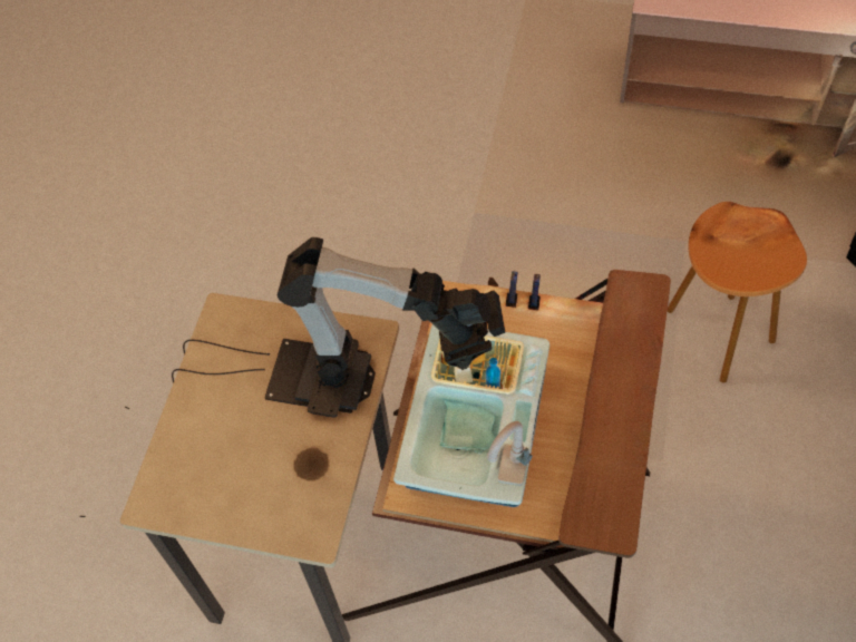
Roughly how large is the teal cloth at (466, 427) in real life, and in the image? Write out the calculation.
True span ≈ 10.2 cm
Edge pixels: (443, 424), (491, 431)
Apparent span = √((491 - 443)² + (431 - 424)²) = 49 px
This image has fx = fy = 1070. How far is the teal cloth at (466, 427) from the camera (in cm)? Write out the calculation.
Depth = focal length · true span / apparent span = 1070 · 10.2 / 49 = 222.7 cm
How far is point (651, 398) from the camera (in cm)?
219.9
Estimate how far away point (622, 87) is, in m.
3.745
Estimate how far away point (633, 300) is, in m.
2.332
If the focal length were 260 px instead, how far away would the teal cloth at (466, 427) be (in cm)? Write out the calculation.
Depth = focal length · true span / apparent span = 260 · 10.2 / 49 = 54.1 cm
